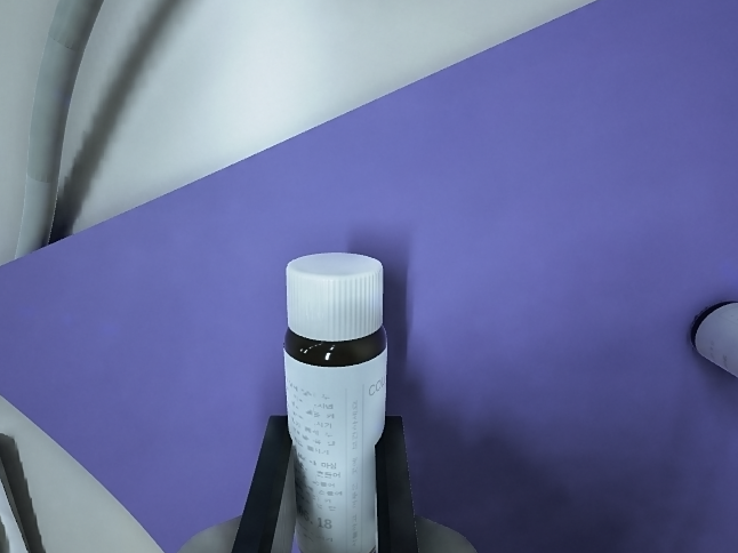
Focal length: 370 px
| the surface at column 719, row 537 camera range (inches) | 7.1 |
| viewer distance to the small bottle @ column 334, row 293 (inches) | 2.8 |
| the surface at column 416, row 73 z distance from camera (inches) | 4.5 |
